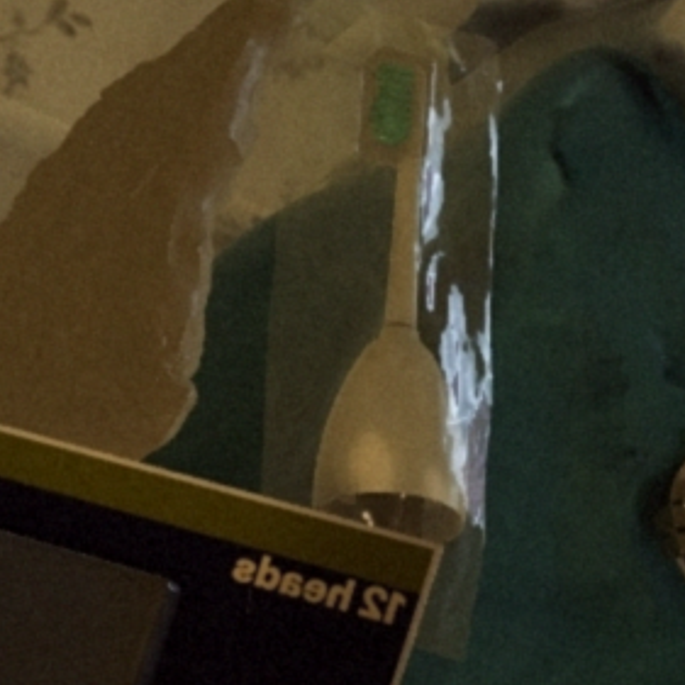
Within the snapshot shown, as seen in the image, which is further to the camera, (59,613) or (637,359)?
(637,359)

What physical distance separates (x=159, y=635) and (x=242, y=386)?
0.17m

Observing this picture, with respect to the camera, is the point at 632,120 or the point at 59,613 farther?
the point at 632,120

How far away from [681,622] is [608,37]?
0.19 m

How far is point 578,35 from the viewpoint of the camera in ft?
3.39

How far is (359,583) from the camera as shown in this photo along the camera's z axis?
2.769 feet

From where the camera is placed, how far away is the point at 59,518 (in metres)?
0.89

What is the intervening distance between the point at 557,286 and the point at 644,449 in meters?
0.05

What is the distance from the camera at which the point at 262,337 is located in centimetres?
102.1

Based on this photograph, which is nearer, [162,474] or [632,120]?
[162,474]

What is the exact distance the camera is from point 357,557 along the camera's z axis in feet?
2.78

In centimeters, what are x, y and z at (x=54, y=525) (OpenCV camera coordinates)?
(-6.8, 4.3, 88.5)

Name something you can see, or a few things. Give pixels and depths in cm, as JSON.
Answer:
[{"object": "brown irregular sheet", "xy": [62, 281], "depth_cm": 96.5}, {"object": "white brush", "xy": [359, 198], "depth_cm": 90.0}]

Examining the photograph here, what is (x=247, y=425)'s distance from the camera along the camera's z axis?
99.6 centimetres

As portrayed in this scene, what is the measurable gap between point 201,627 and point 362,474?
0.05m

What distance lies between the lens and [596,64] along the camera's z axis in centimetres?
98.2

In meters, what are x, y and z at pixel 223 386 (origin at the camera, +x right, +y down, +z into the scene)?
(-0.033, 0.012, 1.021)

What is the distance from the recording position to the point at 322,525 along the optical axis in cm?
85.2
